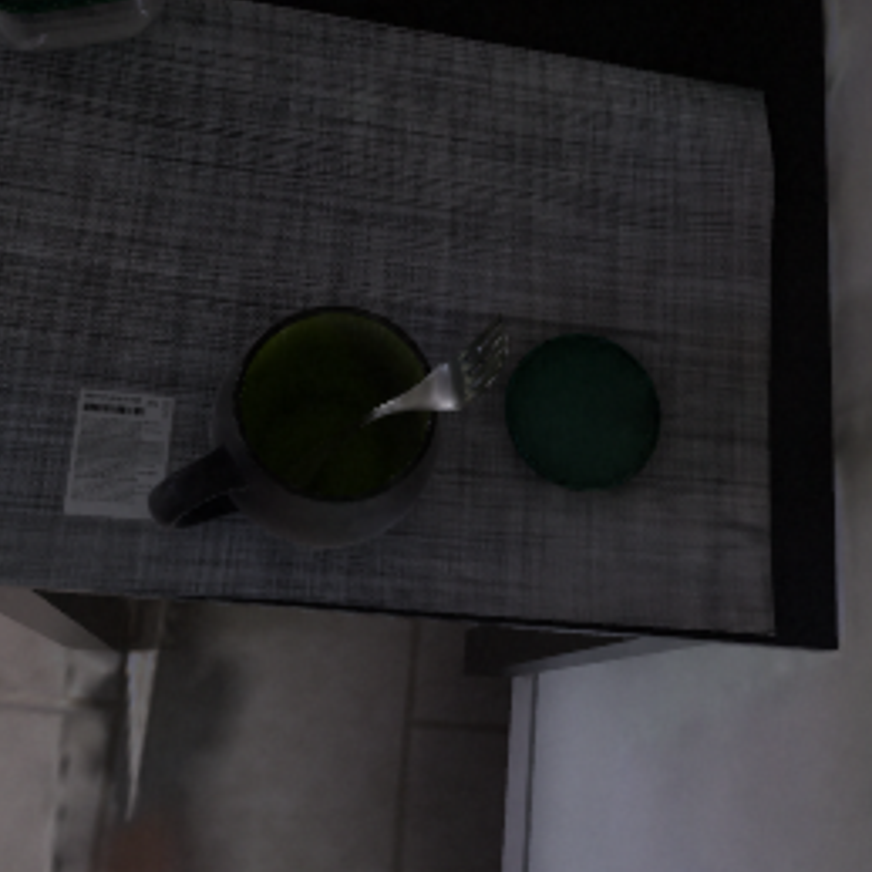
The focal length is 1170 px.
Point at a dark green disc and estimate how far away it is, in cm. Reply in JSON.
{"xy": [577, 385], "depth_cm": 63.9}
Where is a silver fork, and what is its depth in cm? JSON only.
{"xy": [446, 388], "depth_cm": 49.9}
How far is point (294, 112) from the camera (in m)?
0.65
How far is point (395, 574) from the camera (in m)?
0.59
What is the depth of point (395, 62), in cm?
66.9
